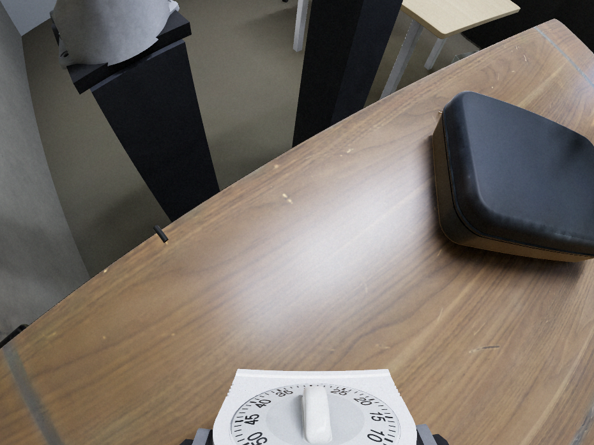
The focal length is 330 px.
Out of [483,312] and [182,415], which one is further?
[483,312]

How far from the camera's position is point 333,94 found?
0.802 m

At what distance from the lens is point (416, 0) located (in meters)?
0.912

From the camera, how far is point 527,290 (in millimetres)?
292

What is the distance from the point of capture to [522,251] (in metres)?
0.281

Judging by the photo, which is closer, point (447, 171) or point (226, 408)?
point (226, 408)

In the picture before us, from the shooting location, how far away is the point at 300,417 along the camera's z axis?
10.8 centimetres

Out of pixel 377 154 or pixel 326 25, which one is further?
pixel 326 25

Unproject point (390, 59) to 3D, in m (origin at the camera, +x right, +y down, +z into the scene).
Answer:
(0.521, -0.912, 1.651)

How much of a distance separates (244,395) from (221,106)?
4.760ft

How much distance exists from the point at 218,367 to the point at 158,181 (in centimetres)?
44.6

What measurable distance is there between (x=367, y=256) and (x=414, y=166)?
11.7 centimetres

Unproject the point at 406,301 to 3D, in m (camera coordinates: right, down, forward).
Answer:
(0.097, 0.070, 0.279)

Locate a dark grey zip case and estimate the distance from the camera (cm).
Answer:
(516, 197), 24.4 cm

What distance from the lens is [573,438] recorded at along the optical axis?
9.00 inches

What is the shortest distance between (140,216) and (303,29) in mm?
1165

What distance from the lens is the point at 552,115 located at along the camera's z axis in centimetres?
40.6

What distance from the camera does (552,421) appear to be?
238 mm
